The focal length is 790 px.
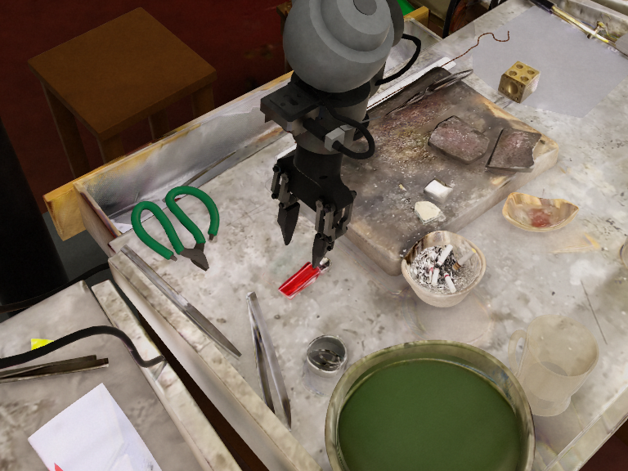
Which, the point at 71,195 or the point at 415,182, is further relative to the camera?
the point at 71,195

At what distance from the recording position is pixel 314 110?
708 millimetres

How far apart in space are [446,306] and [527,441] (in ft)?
0.708

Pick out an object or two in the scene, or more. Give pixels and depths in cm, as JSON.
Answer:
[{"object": "red lighter", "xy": [303, 275], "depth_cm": 94.0}, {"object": "stool", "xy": [106, 82], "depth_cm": 181.2}, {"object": "dark slab", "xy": [460, 144], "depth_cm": 102.9}]

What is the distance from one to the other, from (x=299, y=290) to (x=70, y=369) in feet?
0.885

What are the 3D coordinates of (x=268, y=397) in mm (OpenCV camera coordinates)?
(-49, 174, 849)

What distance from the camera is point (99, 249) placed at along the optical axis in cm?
173.7

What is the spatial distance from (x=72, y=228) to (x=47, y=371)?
49.7 cm

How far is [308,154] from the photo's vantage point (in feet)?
2.562

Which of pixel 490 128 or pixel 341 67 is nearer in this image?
pixel 341 67

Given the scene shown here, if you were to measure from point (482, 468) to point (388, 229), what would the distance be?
32.3 cm

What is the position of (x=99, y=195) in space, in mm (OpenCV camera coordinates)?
(-351, -65, 1295)

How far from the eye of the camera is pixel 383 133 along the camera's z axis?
1.063 metres

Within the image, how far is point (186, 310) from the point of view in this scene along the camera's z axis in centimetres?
91.6

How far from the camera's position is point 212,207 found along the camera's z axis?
39.43 inches

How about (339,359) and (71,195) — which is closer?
(339,359)

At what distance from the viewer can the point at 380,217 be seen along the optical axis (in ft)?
3.172

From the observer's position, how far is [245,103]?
136.3 cm
